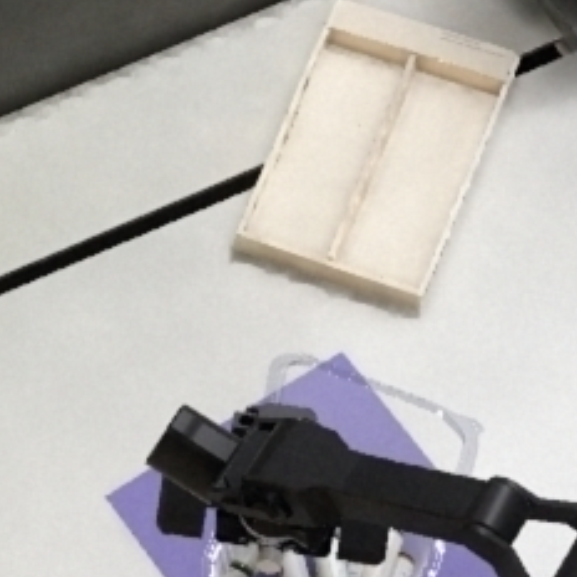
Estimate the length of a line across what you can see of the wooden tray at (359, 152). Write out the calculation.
Real size: about 18.1 cm
Edge pixels: (286, 115), (467, 187)
Apparent size = sqrt((467 - 286)^2 + (187 - 115)^2) = 195 px
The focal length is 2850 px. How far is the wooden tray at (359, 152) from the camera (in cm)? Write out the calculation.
Depth = focal length * real size / apparent size = 2850 * 18.1 / 195 = 264.5 cm
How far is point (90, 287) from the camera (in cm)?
261.9
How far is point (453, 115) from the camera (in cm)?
269.7
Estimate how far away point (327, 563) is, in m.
2.41
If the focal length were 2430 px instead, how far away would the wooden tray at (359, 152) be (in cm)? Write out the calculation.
Depth = focal length * real size / apparent size = 2430 * 18.1 / 195 = 225.6 cm
